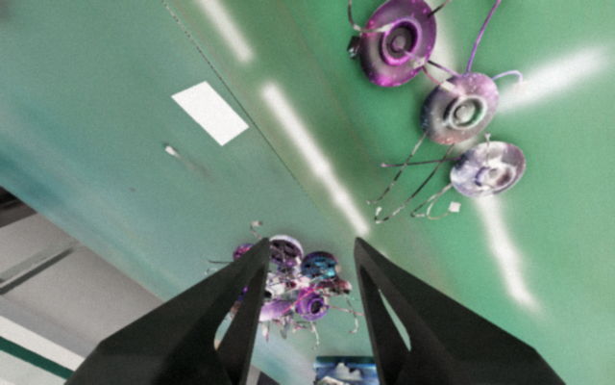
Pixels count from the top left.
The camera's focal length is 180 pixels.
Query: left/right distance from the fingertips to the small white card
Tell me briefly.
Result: 81 mm left, approximately.
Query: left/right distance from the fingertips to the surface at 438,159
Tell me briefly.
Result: 97 mm right, approximately.
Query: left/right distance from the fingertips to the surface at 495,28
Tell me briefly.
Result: 103 mm right, approximately.
